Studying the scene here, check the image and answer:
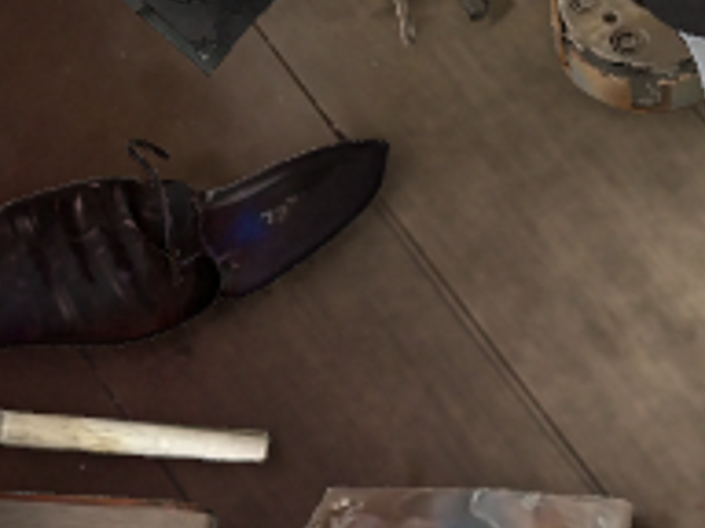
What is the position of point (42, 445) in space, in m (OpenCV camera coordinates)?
(-0.175, 0.103, 2.466)

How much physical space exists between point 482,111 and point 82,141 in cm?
23.6

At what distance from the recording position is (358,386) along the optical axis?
247.7 centimetres

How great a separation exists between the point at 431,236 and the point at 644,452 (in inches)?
7.40

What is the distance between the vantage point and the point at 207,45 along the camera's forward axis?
235.1cm

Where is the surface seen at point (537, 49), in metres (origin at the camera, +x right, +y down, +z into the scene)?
(0.109, -0.127, 2.584)

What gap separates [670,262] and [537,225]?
8.0 cm

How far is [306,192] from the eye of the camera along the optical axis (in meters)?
2.524

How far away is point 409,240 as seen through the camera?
252.3cm

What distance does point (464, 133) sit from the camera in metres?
2.558

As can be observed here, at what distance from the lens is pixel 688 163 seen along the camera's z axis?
2535mm

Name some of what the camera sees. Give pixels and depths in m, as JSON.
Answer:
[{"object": "metal clutch bell", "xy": [581, 71], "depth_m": 2.545}, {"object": "black shoe", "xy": [222, 240], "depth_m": 2.513}]

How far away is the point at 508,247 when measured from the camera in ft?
8.254

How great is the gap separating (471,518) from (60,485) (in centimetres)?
24.5

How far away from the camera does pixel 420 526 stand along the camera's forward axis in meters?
2.375
